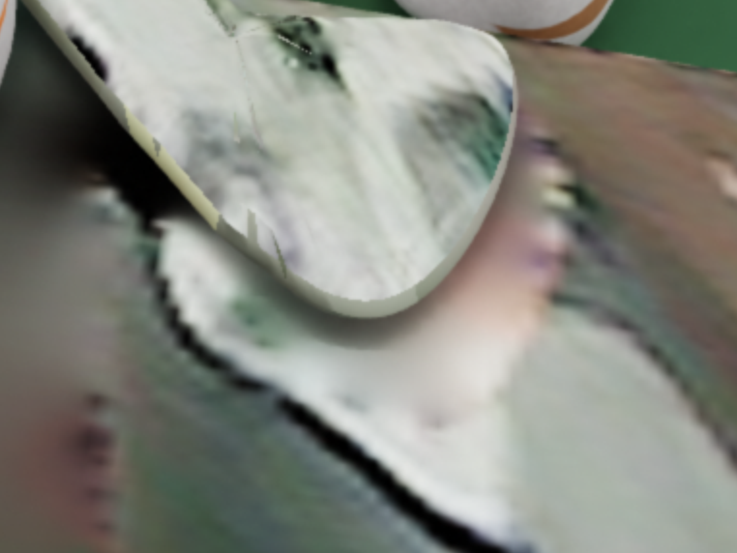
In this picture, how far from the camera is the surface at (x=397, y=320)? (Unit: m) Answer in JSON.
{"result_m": 0.389}

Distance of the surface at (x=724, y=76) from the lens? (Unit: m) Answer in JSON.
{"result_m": 0.467}

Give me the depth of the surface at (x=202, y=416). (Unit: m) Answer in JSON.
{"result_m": 0.361}

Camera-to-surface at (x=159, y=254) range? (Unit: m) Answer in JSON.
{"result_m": 0.386}

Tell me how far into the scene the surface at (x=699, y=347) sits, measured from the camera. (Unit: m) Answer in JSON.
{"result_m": 0.403}

